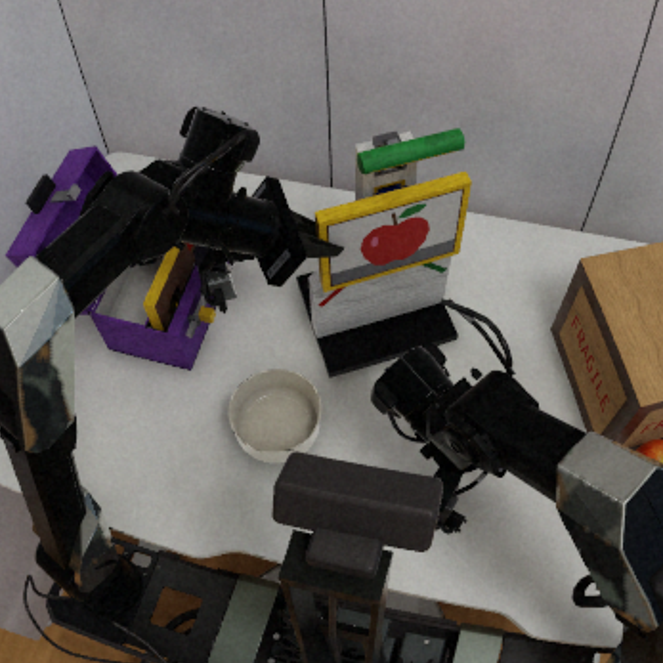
The camera's distance to the crate at column 633, row 371 comes out to 29.7 inches.
The estimated distance from the bowl at column 287, row 427 to the crate at column 633, row 371 is 16.5 inches.
The direct distance between the spot at pixel column 136, row 505 and the spot at pixel column 276, row 8 works out to 25.7 inches.
Between the spot at pixel column 92, row 130 and the spot at pixel column 516, row 360, the one that lies farther from the camera is the spot at pixel column 92, row 130.
The bowl at column 287, row 427 appears at a camera distance of 35.7 inches.
